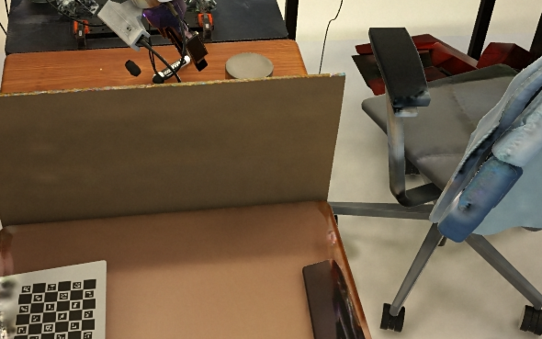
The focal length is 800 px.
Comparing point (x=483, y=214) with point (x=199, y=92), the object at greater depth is point (x=483, y=214).
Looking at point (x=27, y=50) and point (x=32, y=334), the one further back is point (x=27, y=50).
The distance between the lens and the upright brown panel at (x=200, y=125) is 1.34 metres.
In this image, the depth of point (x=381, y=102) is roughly 2.01 metres.
